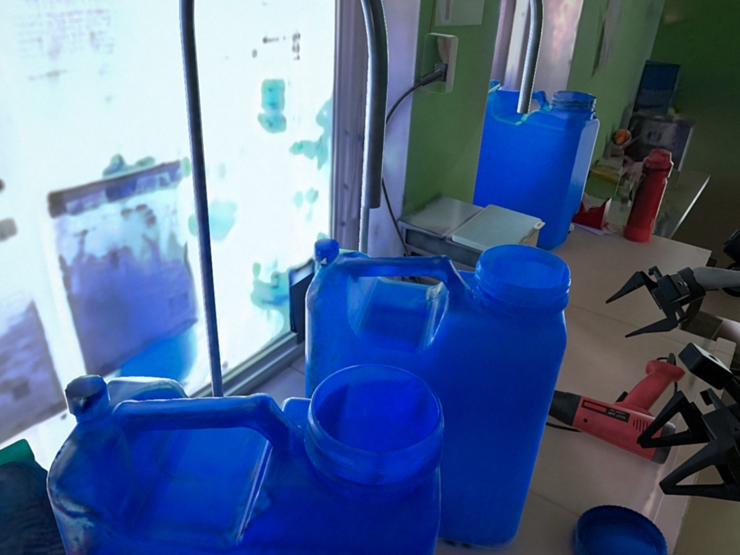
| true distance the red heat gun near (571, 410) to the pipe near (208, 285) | 27.5 inches. |
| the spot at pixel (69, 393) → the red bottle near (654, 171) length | 64.3 inches. |
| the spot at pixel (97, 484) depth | 18.6 inches. |
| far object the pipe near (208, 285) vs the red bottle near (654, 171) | The red bottle. |
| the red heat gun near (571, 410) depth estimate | 41.2 inches. |
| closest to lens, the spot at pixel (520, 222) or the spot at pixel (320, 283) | The spot at pixel (320, 283). |
